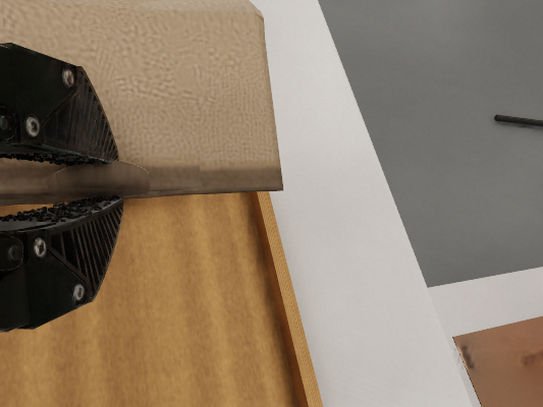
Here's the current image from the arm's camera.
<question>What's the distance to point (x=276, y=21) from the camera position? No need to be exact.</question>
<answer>The camera is 44 centimeters from point (x=276, y=21).</answer>
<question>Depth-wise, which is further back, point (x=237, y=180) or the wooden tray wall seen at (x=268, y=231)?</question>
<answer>My answer is the wooden tray wall seen at (x=268, y=231).</answer>
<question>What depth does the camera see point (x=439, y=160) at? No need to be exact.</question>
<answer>That's 150 centimeters.</answer>
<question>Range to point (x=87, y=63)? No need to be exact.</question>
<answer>Point (x=87, y=63) sits about 21 centimeters away.</answer>
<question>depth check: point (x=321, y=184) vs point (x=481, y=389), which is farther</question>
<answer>Point (x=481, y=389) is more distant.</answer>
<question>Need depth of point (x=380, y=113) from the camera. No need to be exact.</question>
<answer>It's about 154 centimeters away.</answer>
